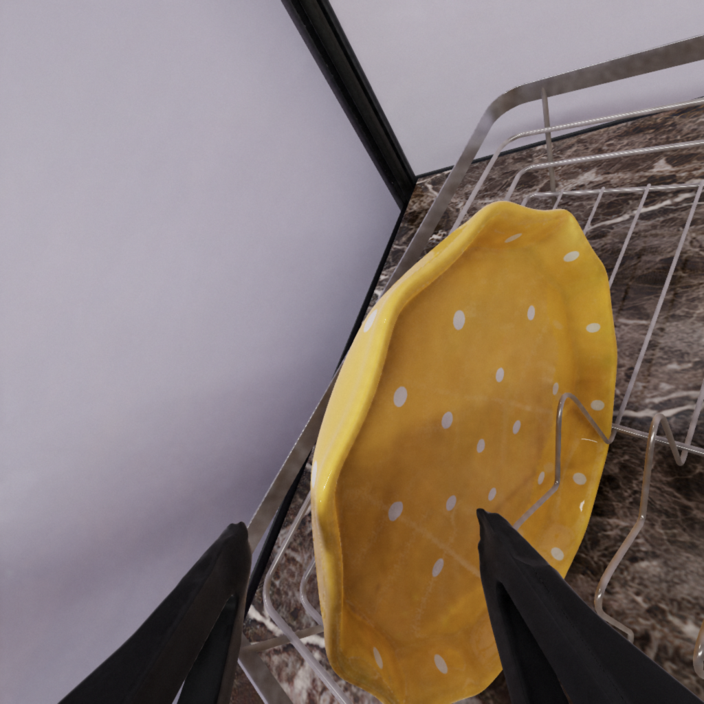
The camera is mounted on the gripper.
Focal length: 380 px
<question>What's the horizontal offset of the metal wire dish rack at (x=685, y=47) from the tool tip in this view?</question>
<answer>19.1 cm right.</answer>
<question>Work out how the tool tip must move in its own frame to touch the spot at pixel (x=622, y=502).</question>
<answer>It's 15.3 cm right, 9.2 cm down and 9.0 cm forward in the gripper's frame.</answer>
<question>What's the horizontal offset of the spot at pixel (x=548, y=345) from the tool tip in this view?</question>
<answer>9.4 cm right.</answer>
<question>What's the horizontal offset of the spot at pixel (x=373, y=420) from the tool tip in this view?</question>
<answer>0.4 cm right.</answer>
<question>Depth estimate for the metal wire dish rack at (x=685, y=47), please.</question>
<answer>Estimated at 21.9 cm.</answer>
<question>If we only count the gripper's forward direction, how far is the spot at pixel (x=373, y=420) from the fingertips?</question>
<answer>3.1 cm along the approach axis.</answer>
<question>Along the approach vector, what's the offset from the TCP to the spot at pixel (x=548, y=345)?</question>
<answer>Approximately 10.3 cm.</answer>
